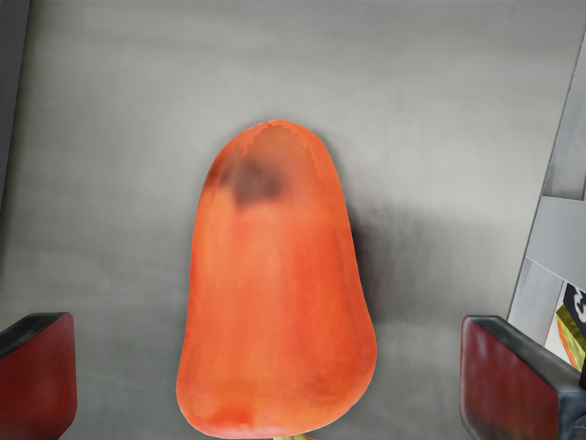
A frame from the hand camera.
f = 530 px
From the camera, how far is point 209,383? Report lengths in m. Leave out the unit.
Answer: 0.12
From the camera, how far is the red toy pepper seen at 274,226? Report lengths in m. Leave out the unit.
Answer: 0.12
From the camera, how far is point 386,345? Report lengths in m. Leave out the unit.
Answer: 0.16
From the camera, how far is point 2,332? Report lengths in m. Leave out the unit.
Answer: 0.09
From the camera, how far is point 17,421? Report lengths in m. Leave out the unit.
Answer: 0.08
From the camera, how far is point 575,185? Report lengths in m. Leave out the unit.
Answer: 0.76
